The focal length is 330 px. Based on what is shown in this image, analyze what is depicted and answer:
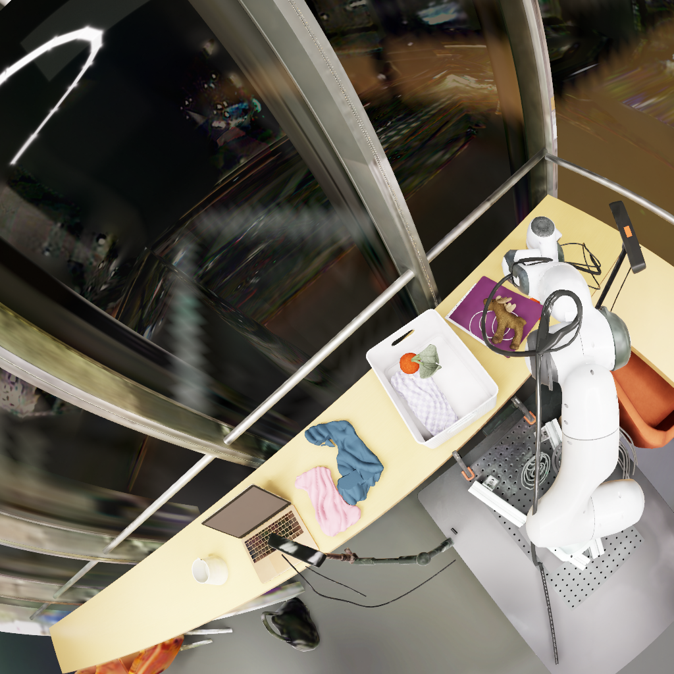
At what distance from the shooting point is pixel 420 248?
1.100 metres

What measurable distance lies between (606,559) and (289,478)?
3.807 ft

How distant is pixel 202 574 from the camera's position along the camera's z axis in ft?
3.639

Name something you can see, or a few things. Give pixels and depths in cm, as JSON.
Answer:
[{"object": "blue cloth", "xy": [349, 445], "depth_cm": 114.0}, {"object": "brown plush animal", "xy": [517, 322], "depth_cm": 105.1}, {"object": "red round toy", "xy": [410, 362], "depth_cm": 108.1}, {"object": "pink cloth", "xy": [321, 482], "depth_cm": 110.9}]

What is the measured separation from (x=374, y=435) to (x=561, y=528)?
30.47 inches

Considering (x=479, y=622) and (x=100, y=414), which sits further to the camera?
(x=479, y=622)

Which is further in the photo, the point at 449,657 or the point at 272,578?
the point at 449,657

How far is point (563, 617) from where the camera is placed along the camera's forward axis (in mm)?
573

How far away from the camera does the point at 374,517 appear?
1.010 m

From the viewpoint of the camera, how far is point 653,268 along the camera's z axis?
90.0cm

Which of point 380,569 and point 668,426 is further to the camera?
point 380,569

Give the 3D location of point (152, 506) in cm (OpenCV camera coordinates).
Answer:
(-83.1, 76.3, 121.1)

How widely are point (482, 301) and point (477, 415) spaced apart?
0.462 metres

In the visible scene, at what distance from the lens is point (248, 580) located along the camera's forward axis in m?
1.060

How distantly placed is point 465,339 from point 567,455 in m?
0.749

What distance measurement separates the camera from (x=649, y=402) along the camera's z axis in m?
0.936

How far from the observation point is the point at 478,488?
0.861m

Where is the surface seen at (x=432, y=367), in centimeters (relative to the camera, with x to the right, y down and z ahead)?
(30.1, 9.7, 102.7)
